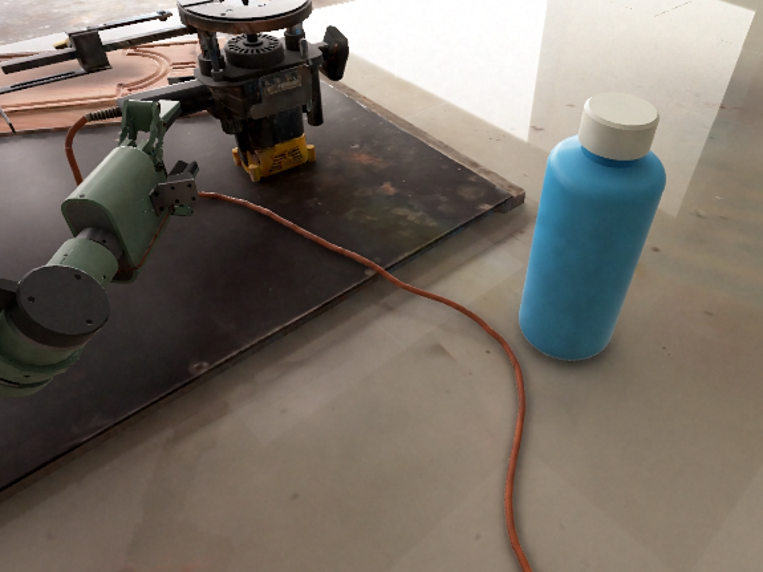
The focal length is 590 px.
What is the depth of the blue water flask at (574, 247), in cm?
59.0
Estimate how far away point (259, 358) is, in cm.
65.6
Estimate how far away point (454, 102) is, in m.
1.120
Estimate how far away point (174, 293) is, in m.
0.685
